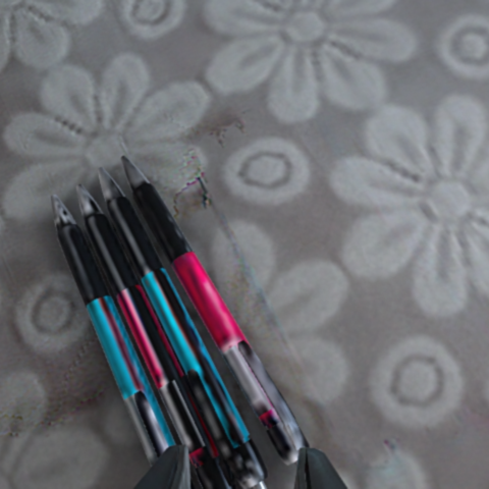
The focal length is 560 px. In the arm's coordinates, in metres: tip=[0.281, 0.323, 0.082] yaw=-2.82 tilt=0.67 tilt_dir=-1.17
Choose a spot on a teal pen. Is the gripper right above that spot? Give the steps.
Teal pen: at (140, 386)
Going straight down, the gripper lands at: (267, 438)
Error right in the image ~ -0.045 m
Error up in the image ~ 0.017 m
Image right, in the arm's axes = (cos(yaw), sin(yaw)) = (cos(-2.82), sin(-2.82)) = (-0.949, -0.316)
Image up, in the arm's axes = (-sin(yaw), cos(yaw)) = (0.316, -0.949)
Move = error right * image right + error up * image up = -0.045 * (-0.949, -0.316) + 0.017 * (0.316, -0.949) = (0.048, -0.002) m
Goal = tip + move = (0.281, 0.323) + (0.048, -0.002) = (0.329, 0.321) m
Length of the move = sqrt(0.048**2 + (-0.002)**2) = 0.048 m
Lined up (within 0.02 m)? 0.048 >= 0.02, so no
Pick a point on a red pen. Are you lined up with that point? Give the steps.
Red pen: at (204, 458)
Going straight down, the gripper lands at: (267, 438)
Error right in the image ~ -0.021 m
Error up in the image ~ -0.007 m
Image right, in the arm's axes = (cos(yaw), sin(yaw)) = (cos(-2.82), sin(-2.82)) = (-0.949, -0.316)
Image up, in the arm's axes = (-sin(yaw), cos(yaw)) = (0.316, -0.949)
Move = error right * image right + error up * image up = -0.021 * (-0.949, -0.316) + (-0.007) * (0.316, -0.949) = (0.018, 0.013) m
Goal = tip + move = (0.281, 0.323) + (0.018, 0.013) = (0.299, 0.336) m
Length of the move = sqrt(0.018**2 + 0.013**2) = 0.022 m
Lined up (within 0.02 m)? 0.022 >= 0.02, so no
